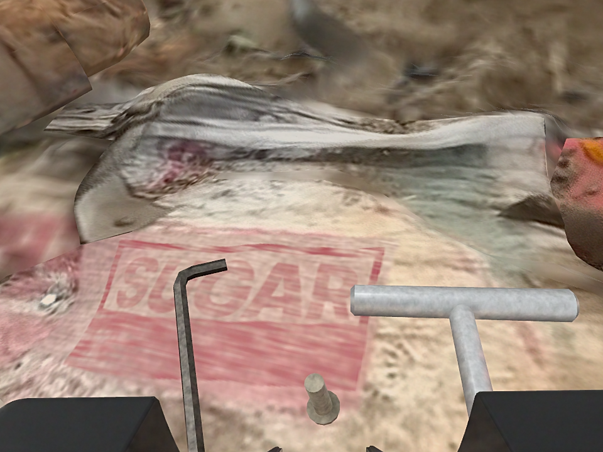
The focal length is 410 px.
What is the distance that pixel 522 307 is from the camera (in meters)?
0.18

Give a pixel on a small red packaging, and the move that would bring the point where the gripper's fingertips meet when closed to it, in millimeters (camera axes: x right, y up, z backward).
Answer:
(587, 174), offset (200, 121, -146)

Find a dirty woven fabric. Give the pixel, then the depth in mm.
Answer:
(217, 120), 326 mm

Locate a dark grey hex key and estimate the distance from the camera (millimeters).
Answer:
(181, 307), 195 millimeters

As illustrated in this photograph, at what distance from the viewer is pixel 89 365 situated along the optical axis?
187 millimetres

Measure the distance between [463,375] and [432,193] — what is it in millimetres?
144

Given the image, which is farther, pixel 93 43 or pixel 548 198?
pixel 93 43

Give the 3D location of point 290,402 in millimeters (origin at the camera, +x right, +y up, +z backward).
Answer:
(-5, -75, -172)

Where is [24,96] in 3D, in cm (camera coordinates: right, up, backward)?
(-21.2, 9.9, -31.4)

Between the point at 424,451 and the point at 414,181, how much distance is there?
0.591 feet

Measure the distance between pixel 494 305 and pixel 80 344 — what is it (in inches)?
7.79

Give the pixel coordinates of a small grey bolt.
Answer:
(326, 402)

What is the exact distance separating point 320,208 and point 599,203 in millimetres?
191

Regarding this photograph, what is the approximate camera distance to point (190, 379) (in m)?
0.17

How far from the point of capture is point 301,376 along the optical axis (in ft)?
0.59

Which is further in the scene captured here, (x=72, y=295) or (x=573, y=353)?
(x=72, y=295)

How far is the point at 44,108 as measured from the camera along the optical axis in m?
0.33

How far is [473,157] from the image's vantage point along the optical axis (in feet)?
0.97

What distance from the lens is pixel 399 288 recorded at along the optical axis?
0.19 metres

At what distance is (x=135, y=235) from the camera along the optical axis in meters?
0.24

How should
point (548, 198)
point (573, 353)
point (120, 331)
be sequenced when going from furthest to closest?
1. point (548, 198)
2. point (120, 331)
3. point (573, 353)
